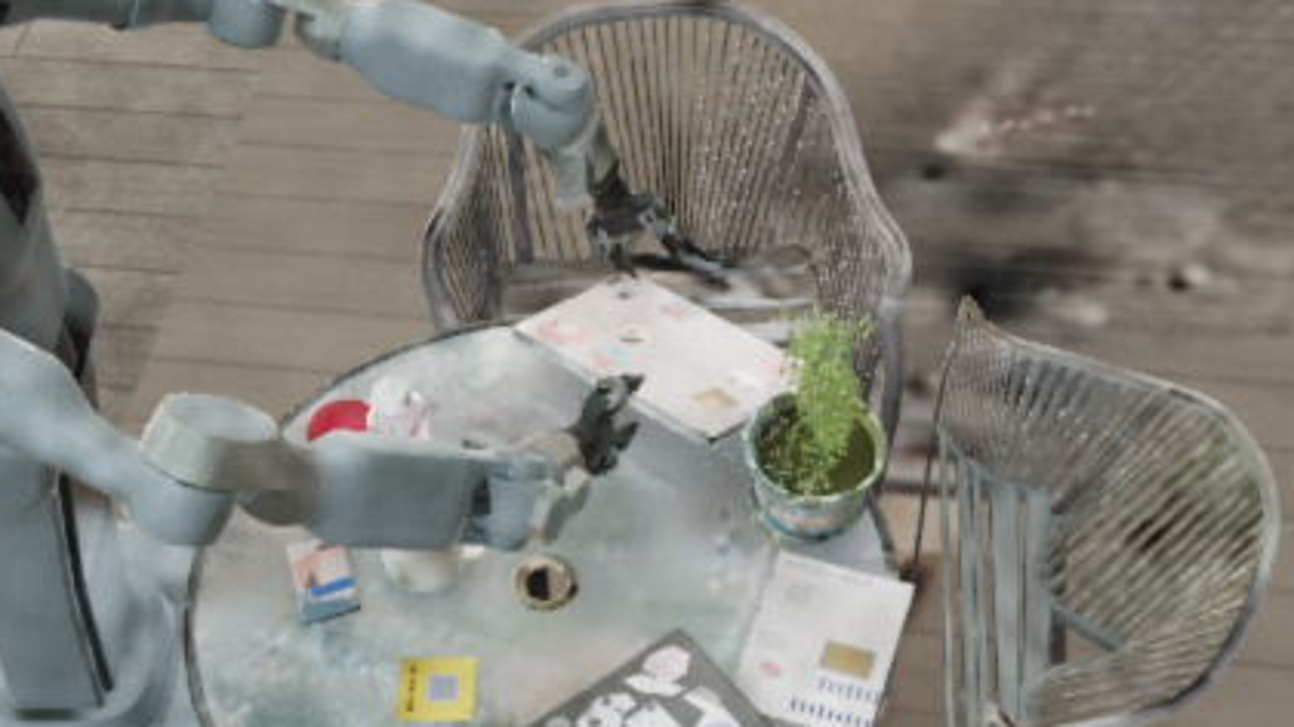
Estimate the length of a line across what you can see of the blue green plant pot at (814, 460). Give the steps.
Actual size ≈ 15.1 cm
Opposite edges: (761, 406), (883, 462)
Apparent size = √((883 − 761)² + (462 − 406)²) = 134 px
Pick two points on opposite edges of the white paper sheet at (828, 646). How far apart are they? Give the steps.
Actual size ≈ 15.2 cm
Opposite edges: (754, 624), (890, 665)
Apparent size = √((890 − 754)² + (665 − 624)²) = 142 px
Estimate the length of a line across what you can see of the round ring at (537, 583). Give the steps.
Actual size ≈ 7.5 cm
Opposite edges: (512, 583), (579, 583)
Apparent size = 579 − 512 = 67 px
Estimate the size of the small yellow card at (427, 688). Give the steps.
Actual size ≈ 8.3 cm
Opposite edges: (397, 688), (474, 688)
Apparent size = 474 − 397 = 77 px
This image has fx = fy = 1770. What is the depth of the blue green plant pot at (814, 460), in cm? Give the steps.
Depth = focal length × actual size / apparent size = 1770 × 15.1 / 134 = 199.5 cm
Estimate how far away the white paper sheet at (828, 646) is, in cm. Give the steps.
Depth = focal length × actual size / apparent size = 1770 × 15.2 / 142 = 189.5 cm
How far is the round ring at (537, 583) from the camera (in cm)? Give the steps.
Depth = focal length × actual size / apparent size = 1770 × 7.5 / 67 = 198.1 cm
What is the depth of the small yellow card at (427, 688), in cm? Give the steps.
Depth = focal length × actual size / apparent size = 1770 × 8.3 / 77 = 190.8 cm
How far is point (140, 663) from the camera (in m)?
2.361
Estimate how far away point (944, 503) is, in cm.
233.7
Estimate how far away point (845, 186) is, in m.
2.401
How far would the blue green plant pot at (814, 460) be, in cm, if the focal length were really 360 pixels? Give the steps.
Depth = focal length × actual size / apparent size = 360 × 15.1 / 134 = 40.6 cm
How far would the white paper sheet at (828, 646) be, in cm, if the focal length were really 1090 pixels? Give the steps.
Depth = focal length × actual size / apparent size = 1090 × 15.2 / 142 = 116.7 cm
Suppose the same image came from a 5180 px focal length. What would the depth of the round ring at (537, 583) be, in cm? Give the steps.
Depth = focal length × actual size / apparent size = 5180 × 7.5 / 67 = 579.9 cm
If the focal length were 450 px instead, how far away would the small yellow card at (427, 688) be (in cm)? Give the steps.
Depth = focal length × actual size / apparent size = 450 × 8.3 / 77 = 48.5 cm
